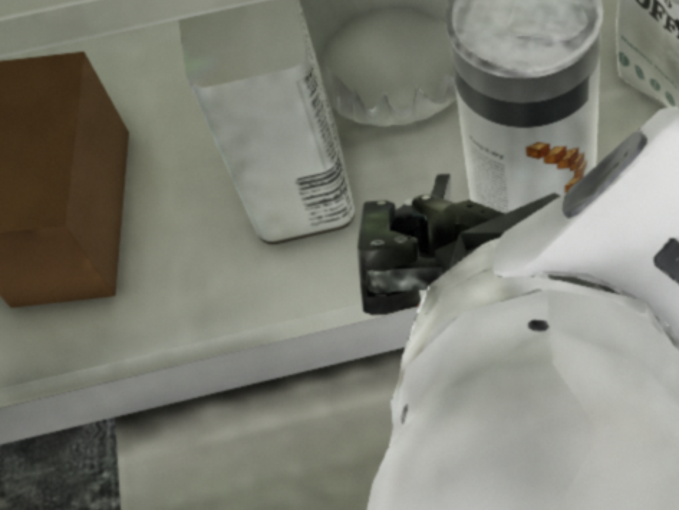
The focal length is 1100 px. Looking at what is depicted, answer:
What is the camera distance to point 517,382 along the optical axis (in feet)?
0.783

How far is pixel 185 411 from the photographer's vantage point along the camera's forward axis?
744 millimetres

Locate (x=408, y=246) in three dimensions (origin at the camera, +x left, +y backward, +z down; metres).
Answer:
(-0.026, -0.413, -0.003)

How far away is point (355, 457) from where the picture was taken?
0.704 m

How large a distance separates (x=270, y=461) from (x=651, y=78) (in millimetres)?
348

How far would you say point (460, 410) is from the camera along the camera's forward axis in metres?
0.238

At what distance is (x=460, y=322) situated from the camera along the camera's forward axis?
0.938 feet

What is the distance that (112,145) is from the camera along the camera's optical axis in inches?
29.17

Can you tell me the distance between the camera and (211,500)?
2.319 feet

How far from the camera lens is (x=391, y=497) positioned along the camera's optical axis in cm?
22.9

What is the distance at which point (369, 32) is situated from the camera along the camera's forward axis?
0.786 m

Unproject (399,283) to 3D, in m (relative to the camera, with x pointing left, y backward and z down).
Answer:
(-0.023, -0.415, 0.011)

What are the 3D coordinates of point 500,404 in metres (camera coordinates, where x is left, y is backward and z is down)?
(-0.035, -0.232, 0.032)
